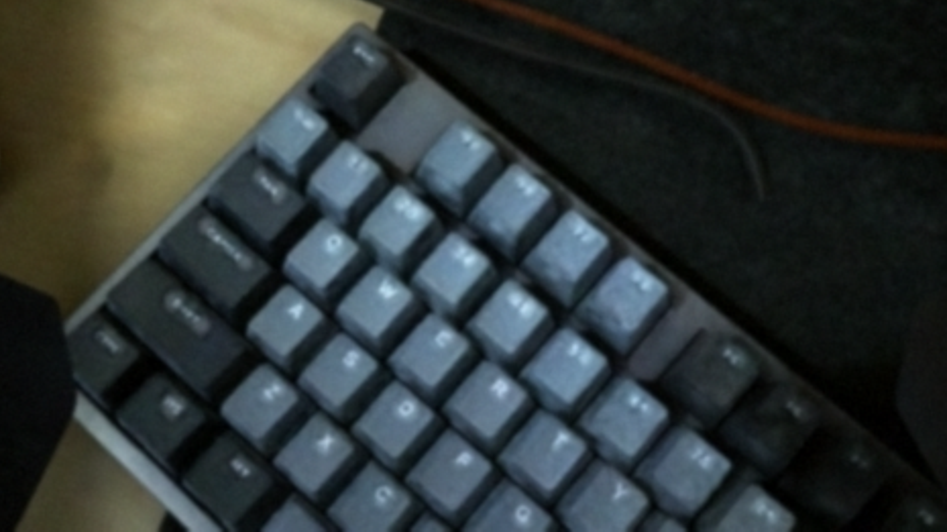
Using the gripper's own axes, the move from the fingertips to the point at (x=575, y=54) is 0.034 m right, 0.058 m down and 0.236 m forward.
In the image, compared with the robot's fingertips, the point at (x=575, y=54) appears higher.
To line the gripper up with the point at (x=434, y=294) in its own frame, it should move 0.008 m left and 0.094 m down.
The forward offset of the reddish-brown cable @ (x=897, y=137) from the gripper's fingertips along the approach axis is 0.214 m.
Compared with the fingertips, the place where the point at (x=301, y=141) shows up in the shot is higher.
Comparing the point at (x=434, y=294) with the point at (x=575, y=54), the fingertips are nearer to the point at (x=434, y=294).
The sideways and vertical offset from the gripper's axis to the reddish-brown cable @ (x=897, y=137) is 0.129 m right and 0.076 m down.
